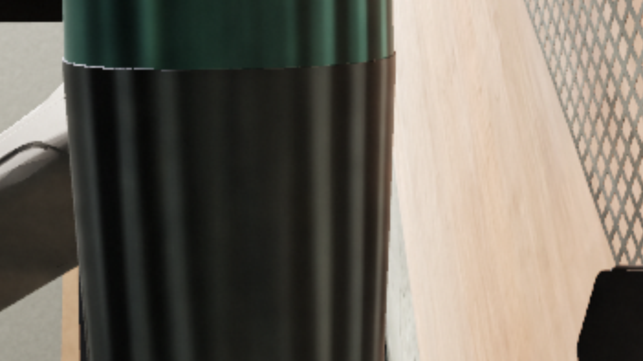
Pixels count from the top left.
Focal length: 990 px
How far is it from the spot at pixel (548, 0) over to the grey metal mesh sheet at pixel (609, 198)?

146 mm

Say the depth of the grey metal mesh sheet at pixel (609, 198).

512 mm

Need depth of the spot at pixel (431, 213) from the camera.

1061 mm

Determine whether the spot at pixel (566, 239) is positioned at a distance of less than 300 mm from the camera. Yes or no?

no

Depth of the spot at pixel (295, 101) from the viewer?

150 mm

What distance separates the spot at pixel (310, 112) from the camera?

151 mm

depth check: the spot at pixel (275, 266) vs the spot at pixel (548, 0), which is farther

the spot at pixel (548, 0)

